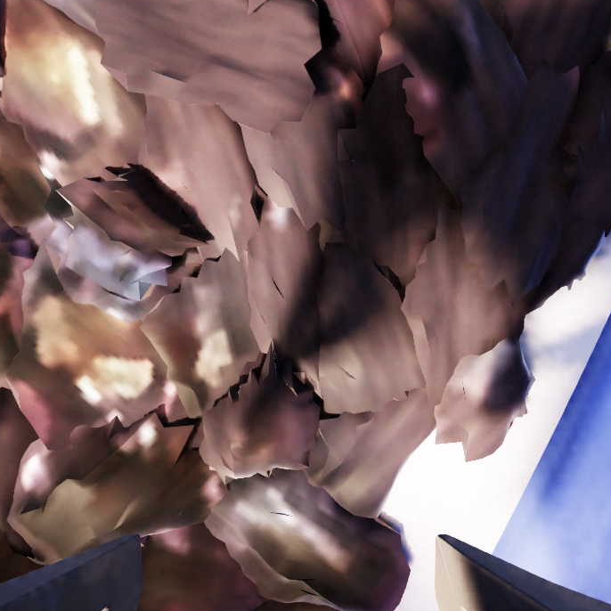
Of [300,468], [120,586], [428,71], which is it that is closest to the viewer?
[120,586]

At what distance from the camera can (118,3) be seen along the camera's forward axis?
122mm

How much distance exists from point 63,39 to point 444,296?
14.8cm

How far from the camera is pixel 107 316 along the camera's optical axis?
0.467ft

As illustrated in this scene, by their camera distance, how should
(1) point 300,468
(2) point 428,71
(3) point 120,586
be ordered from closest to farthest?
(3) point 120,586, (2) point 428,71, (1) point 300,468

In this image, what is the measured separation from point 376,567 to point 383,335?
7.9cm

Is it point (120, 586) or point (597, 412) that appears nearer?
point (120, 586)

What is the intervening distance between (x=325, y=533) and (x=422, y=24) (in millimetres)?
164

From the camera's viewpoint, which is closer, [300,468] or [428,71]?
[428,71]

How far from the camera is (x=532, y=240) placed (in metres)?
0.13

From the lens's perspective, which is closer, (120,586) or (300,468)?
(120,586)

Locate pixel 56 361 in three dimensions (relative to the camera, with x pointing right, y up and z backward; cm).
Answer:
(-8.3, -1.8, -13.6)

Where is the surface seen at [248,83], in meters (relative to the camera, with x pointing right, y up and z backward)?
(-0.016, 0.063, -0.115)

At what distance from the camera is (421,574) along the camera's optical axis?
14.7 centimetres

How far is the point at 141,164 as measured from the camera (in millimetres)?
134

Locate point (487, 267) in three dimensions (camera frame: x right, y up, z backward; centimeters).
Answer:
(5.6, 1.2, -12.5)

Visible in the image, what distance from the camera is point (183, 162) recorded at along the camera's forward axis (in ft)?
0.44

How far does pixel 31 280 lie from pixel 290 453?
103 mm

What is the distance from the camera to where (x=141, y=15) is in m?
0.12

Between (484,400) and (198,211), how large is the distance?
11.1 centimetres

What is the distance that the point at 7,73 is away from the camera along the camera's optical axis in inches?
5.20

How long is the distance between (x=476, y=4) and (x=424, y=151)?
0.05 meters

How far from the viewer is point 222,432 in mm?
131
